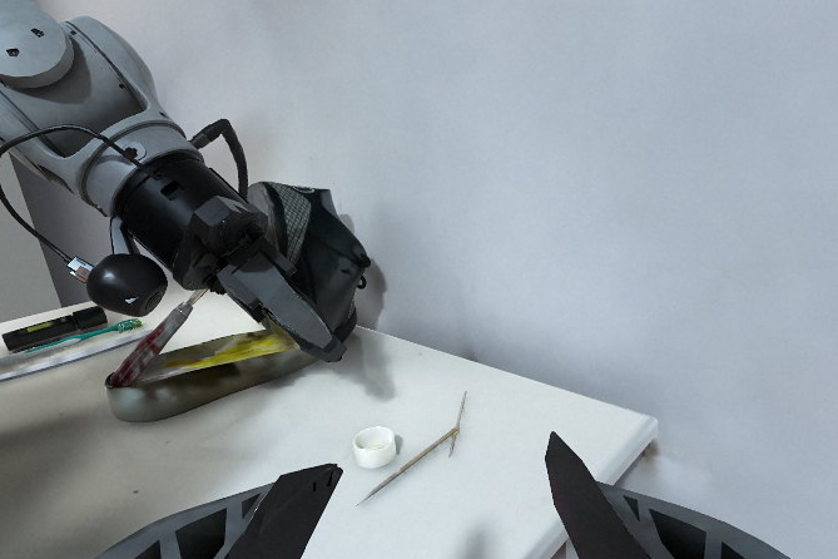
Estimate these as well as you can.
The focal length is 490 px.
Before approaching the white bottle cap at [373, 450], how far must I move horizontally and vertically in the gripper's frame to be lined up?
4.5 cm to the left and 10.7 cm down
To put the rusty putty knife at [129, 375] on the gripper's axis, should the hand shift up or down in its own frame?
down
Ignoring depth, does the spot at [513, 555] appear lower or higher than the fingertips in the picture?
lower
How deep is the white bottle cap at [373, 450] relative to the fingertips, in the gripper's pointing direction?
22.3 cm
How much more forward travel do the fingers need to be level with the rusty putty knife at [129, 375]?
33.7 cm
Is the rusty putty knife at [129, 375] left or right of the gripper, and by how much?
28.6 cm to the left
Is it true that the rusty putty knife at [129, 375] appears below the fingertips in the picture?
no
